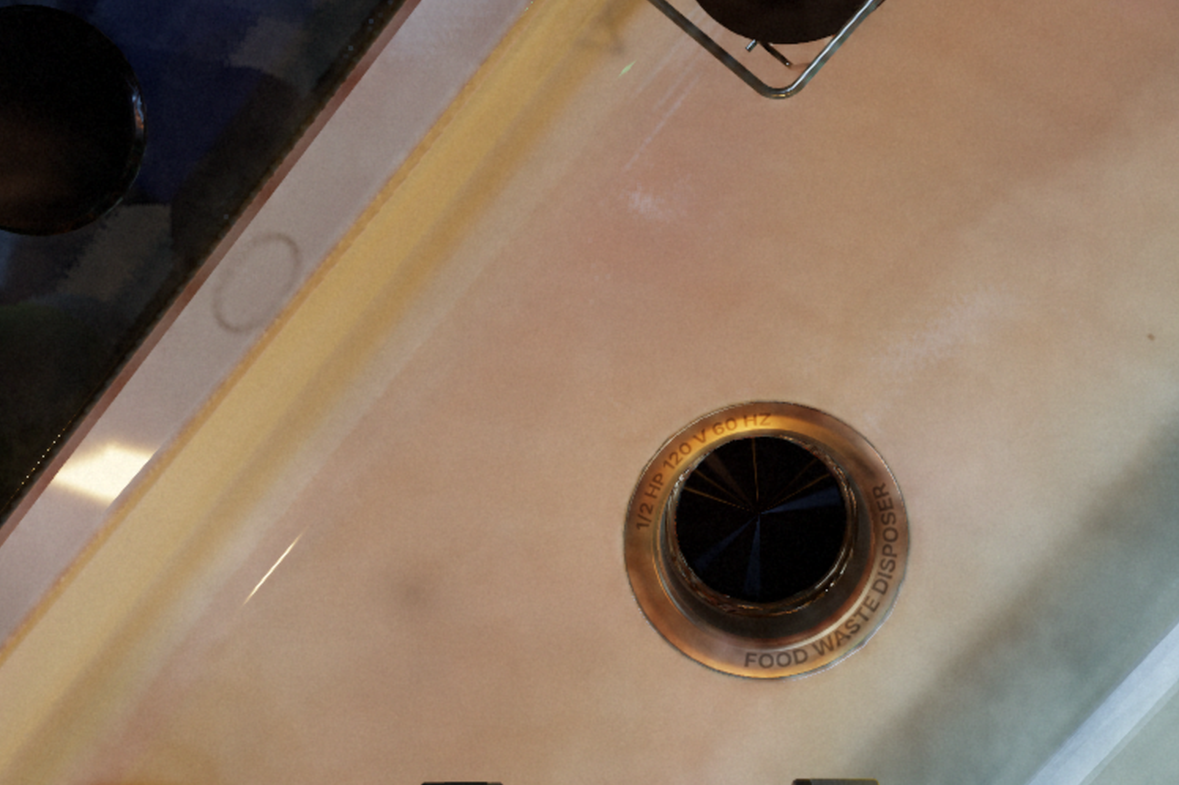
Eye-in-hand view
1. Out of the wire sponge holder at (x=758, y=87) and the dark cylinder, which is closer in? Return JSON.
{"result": "dark cylinder"}
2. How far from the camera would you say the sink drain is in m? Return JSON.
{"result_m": 0.710}
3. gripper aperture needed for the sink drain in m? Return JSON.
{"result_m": 0.114}
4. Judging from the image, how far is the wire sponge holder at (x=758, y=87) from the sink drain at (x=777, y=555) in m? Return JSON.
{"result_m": 0.283}
